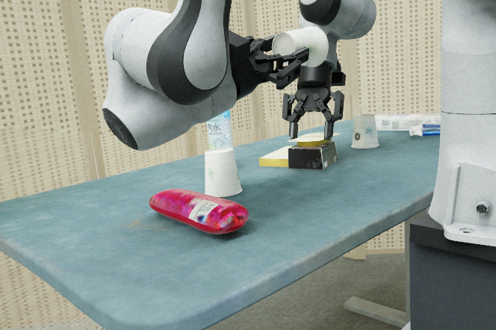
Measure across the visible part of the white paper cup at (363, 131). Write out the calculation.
True size ≈ 6.0 cm
Edges: (353, 131), (377, 131)
Apparent size = 377 − 353 = 24 px
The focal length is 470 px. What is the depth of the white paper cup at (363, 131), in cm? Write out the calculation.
Depth = focal length × true size / apparent size = 470 × 6.0 / 24 = 117.5 cm
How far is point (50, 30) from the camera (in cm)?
141.1
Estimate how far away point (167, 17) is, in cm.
53.8
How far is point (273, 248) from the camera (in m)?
0.61
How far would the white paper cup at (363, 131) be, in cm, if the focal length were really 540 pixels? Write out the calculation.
Depth = focal length × true size / apparent size = 540 × 6.0 / 24 = 135.0 cm
